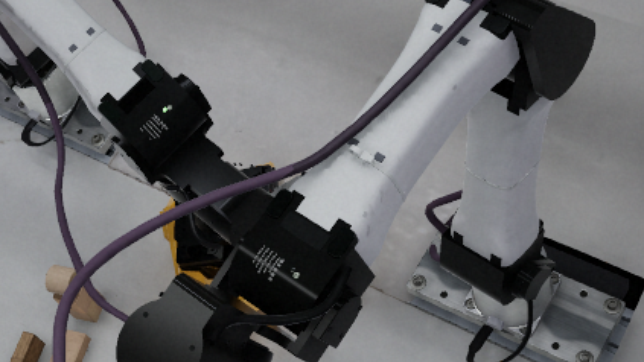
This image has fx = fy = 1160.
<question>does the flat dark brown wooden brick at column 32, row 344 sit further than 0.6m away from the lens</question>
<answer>yes</answer>
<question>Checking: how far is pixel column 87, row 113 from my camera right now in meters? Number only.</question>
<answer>1.39</answer>
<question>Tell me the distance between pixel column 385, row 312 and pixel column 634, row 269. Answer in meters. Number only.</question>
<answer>0.25</answer>
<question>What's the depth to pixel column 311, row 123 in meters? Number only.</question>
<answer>1.34</answer>
